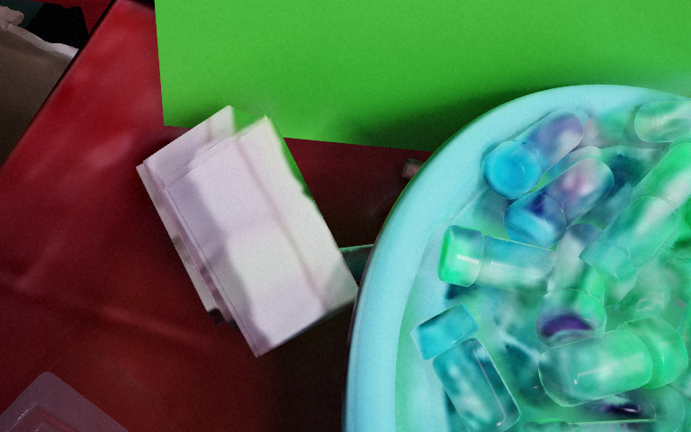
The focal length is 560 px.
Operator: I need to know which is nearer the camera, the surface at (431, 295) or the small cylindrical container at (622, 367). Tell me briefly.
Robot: The small cylindrical container at (622, 367).
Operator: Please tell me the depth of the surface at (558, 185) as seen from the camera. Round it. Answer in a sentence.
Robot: The surface at (558, 185) sits about 22 centimetres away.
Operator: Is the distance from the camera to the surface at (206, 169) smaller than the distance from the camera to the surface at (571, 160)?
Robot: yes
